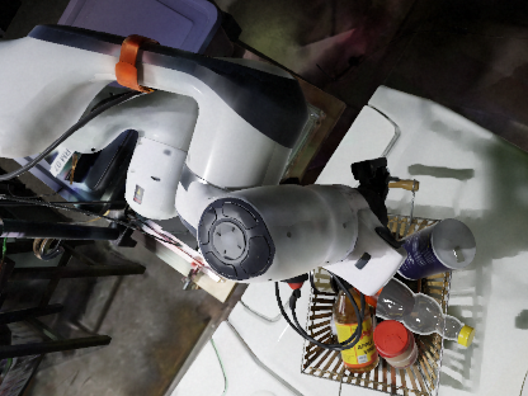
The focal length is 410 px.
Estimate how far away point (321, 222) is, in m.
0.36
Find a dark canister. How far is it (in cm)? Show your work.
Location: (453, 243)
Edge pixels: (429, 226), (440, 272)
Size in the image = sqrt((440 - 429)^2 + (272 - 226)^2) = 47 px
Actual size ≈ 8.0 cm
Distance = focal length * actual size / size in the image = 410 * 8.0 / 47 = 69.8 cm
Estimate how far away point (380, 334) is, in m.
0.73
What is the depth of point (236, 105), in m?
0.35
